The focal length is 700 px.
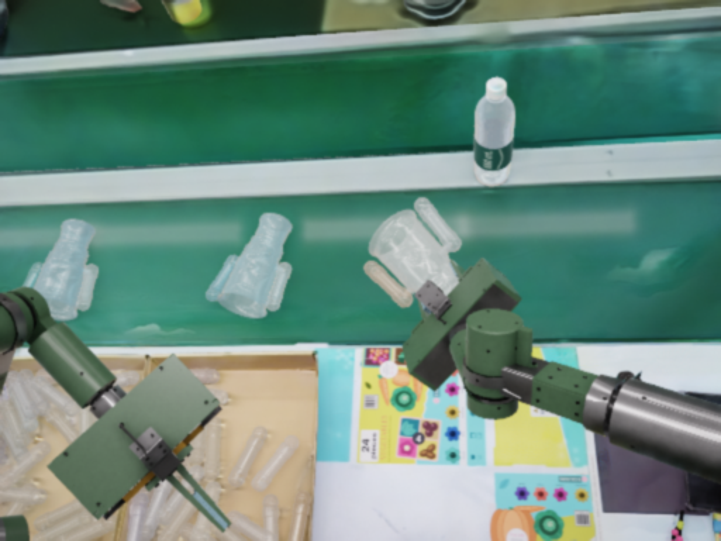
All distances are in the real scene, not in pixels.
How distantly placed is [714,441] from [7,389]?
106.8cm

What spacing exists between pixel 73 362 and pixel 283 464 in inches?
18.00

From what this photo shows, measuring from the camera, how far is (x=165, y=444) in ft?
2.182

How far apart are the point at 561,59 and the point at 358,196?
0.505m

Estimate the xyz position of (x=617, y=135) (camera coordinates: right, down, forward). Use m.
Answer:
(0.476, -0.249, 1.292)

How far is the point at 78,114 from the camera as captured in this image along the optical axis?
1508mm

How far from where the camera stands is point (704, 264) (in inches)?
44.86

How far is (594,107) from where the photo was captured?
4.360 ft

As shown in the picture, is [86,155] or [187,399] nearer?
[187,399]

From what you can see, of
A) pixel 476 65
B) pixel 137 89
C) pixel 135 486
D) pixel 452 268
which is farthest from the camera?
pixel 137 89

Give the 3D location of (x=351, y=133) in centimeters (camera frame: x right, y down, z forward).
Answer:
(-1.8, -27.2, 138.1)

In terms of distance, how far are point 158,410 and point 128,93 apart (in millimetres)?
1028

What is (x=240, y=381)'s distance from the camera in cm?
112.9

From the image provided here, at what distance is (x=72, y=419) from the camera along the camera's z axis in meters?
1.138

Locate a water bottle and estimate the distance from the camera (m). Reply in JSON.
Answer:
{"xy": [490, 152], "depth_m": 1.160}

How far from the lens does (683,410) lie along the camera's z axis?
55.4 centimetres

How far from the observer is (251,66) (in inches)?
59.25

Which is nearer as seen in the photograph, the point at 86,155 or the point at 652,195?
the point at 652,195
